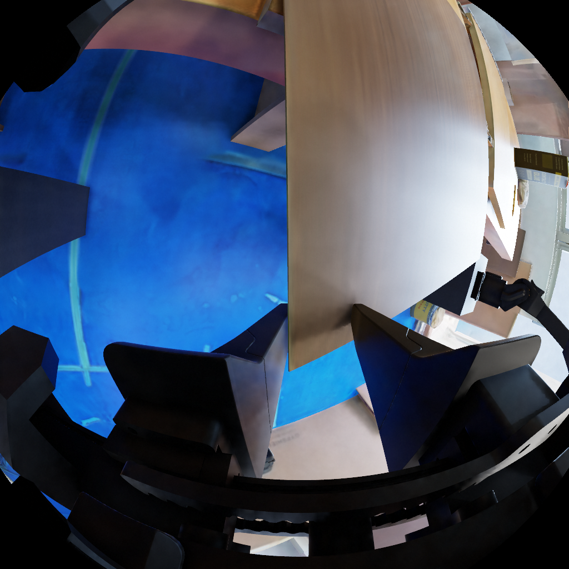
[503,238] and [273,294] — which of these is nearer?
[503,238]

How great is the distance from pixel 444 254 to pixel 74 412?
120.2 centimetres

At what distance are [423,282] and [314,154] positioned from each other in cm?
12.8

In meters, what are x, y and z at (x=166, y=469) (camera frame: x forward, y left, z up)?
(0.030, 0.022, -0.034)

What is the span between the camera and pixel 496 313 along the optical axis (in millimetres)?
1173

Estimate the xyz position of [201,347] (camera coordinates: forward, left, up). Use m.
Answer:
(0.796, 0.304, -0.229)

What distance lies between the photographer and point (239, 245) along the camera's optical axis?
0.762 meters

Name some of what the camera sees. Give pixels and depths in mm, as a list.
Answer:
- rectangular sheet (415, 184): 108 mm

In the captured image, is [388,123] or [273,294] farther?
[273,294]

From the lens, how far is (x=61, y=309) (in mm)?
501

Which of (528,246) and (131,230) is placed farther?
(528,246)

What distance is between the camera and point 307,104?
0.061 m

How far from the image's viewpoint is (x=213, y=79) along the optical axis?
0.525 metres

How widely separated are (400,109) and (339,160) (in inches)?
2.35

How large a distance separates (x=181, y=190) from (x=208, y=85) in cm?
37.2

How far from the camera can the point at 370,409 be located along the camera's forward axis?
136.2cm

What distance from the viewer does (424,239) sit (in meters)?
0.131

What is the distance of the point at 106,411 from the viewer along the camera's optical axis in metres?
0.651
